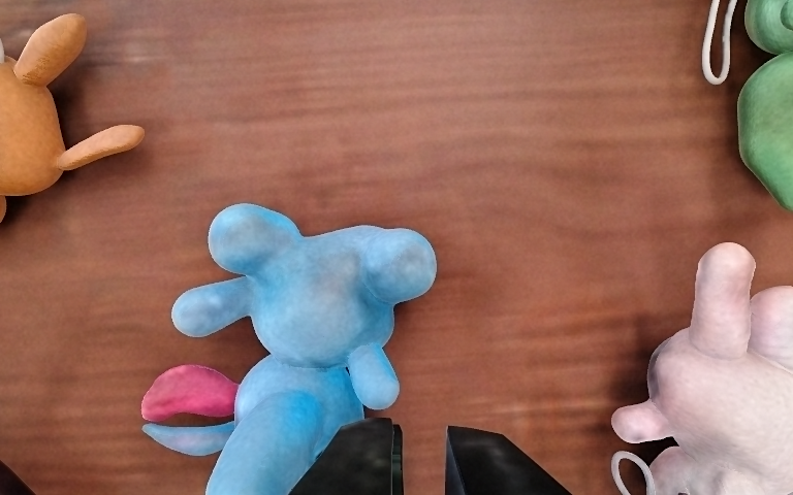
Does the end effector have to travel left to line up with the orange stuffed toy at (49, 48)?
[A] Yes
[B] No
[A]
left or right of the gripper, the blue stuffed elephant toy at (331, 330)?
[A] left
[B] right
[A]
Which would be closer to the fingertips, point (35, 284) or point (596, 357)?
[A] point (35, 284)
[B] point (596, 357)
[B]
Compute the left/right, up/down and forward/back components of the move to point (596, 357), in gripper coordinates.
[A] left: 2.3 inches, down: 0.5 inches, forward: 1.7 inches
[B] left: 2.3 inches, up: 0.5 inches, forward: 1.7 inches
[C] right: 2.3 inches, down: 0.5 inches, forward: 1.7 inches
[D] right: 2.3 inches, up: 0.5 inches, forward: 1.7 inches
[D]
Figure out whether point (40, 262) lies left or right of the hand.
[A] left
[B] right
[A]
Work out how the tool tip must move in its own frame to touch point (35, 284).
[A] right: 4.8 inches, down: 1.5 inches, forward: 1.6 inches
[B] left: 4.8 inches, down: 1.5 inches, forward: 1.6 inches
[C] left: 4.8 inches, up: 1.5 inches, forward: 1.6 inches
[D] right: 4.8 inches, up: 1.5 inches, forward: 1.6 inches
[C]
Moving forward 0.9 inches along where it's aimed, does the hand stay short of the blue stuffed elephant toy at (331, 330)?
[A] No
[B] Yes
[A]
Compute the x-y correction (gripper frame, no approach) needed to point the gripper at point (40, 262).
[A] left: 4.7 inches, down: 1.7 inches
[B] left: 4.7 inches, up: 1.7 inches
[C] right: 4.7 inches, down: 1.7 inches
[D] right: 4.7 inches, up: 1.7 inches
[B]
